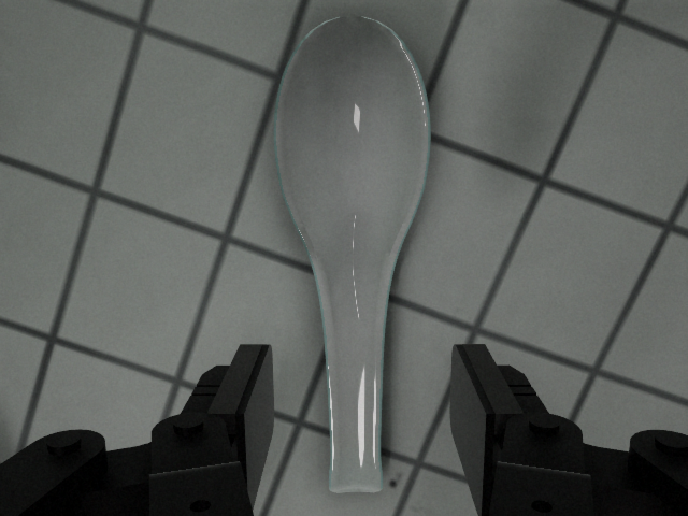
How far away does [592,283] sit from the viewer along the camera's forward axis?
0.665 feet

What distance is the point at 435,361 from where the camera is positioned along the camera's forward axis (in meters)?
0.21

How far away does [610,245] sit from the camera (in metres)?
0.20

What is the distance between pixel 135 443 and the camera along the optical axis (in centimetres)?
21.5

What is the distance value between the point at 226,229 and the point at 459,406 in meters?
0.09

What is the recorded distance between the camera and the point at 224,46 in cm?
18.7

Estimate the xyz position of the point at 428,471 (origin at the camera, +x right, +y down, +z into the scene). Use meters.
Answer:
(0.027, 0.068, 0.218)

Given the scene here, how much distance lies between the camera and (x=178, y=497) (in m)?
0.09

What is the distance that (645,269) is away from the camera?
20.2 centimetres

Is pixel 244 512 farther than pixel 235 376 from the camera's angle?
No

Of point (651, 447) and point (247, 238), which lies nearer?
point (651, 447)

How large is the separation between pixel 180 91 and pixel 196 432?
11.0cm

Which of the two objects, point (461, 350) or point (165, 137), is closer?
point (461, 350)

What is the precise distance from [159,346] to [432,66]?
114 millimetres

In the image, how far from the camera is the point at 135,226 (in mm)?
199

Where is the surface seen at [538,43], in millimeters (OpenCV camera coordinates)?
(53, -58, 186)

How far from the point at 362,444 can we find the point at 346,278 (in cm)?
5.1
